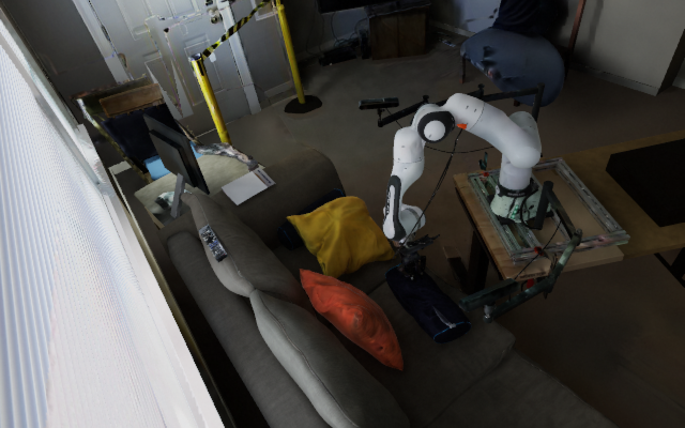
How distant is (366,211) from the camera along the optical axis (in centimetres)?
211.6

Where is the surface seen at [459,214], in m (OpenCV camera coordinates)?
(0.808, 0.004, 2.918)

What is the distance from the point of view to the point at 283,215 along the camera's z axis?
2.172m

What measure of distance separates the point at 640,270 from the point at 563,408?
1.373 metres

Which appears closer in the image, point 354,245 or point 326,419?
point 326,419

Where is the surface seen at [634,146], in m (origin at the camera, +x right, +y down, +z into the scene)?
(1.330, -0.310, 1.931)

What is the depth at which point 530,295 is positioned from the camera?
4.034 feet

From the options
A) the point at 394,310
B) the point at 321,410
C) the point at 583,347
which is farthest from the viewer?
the point at 583,347

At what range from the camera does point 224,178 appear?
8.256ft

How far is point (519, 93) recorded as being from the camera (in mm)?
2084

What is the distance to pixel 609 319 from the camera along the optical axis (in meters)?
2.226

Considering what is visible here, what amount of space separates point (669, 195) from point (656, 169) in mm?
150

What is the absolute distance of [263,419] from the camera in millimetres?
2075

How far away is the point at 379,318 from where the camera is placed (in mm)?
1531

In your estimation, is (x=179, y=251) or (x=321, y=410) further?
(x=179, y=251)

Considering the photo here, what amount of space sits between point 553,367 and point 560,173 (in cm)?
96.1

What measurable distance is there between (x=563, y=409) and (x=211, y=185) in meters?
2.021
